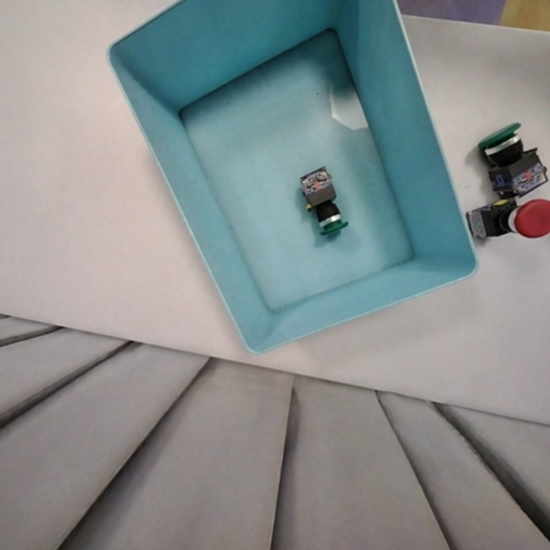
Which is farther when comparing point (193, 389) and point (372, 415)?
point (193, 389)

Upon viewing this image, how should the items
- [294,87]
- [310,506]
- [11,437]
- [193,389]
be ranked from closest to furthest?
[310,506] < [11,437] < [294,87] < [193,389]

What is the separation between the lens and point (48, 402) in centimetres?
26.4

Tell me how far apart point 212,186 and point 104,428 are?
0.29m

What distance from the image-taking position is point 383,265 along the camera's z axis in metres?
0.30

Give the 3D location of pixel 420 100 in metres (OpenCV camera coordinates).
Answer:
(0.124, -0.148, 0.178)

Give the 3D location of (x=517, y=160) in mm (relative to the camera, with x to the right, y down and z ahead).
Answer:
(272, -129, 233)

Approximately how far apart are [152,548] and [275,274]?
25.3cm

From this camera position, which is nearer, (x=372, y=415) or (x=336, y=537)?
(x=336, y=537)

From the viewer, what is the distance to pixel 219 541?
0.519 feet

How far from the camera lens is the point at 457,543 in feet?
0.58

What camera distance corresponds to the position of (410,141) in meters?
0.21

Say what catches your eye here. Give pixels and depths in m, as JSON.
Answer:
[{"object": "red button", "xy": [520, 219], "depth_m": 0.205}, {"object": "green button", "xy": [523, 165], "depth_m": 0.232}, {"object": "blue box", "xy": [212, 101], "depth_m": 0.284}]

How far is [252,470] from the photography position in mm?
202

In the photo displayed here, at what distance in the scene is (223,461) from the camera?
0.689 feet

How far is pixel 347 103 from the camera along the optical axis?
0.27 metres

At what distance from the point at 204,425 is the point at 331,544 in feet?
0.47

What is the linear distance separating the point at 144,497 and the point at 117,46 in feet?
1.23
